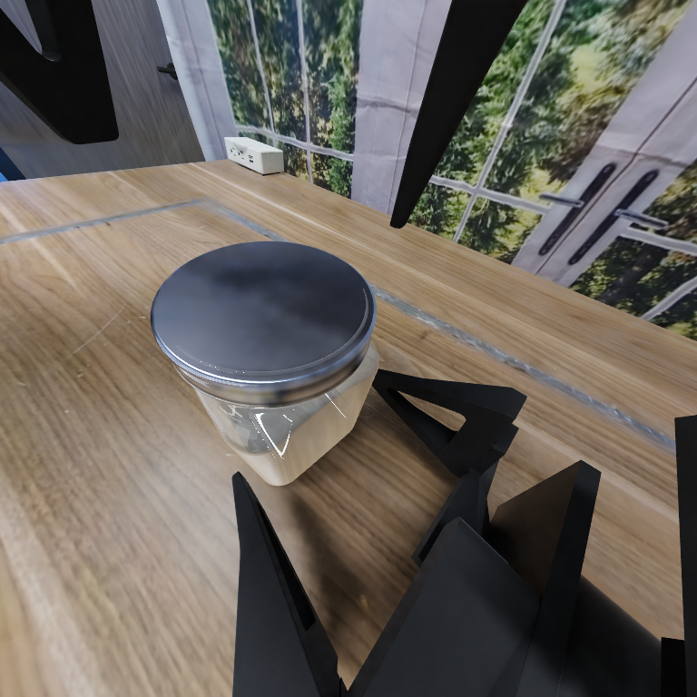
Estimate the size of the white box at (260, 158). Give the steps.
Actual size ~ 15.8 cm
Endpoints: (225, 144), (283, 167)
Size in pixels = sqrt((283 - 225)**2 + (167 - 144)**2) = 62 px
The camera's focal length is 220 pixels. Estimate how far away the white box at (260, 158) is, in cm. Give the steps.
Depth = focal length * actual size / size in pixels = 220 * 15.8 / 62 = 56.1 cm
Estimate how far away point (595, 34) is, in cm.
25.6
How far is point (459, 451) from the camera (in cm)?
12.2
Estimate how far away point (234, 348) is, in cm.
7.1
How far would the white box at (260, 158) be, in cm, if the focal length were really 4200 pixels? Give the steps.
Depth = focal length * actual size / size in pixels = 4200 * 15.8 / 62 = 1070.3 cm
